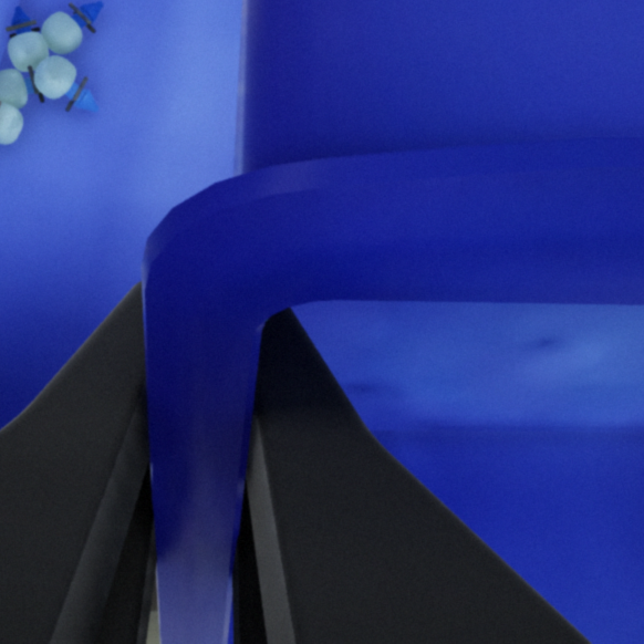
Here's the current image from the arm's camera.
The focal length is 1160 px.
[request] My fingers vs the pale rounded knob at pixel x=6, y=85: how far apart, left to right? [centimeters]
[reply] left 7.5
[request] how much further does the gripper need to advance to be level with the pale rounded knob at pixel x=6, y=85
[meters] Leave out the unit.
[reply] 0.239
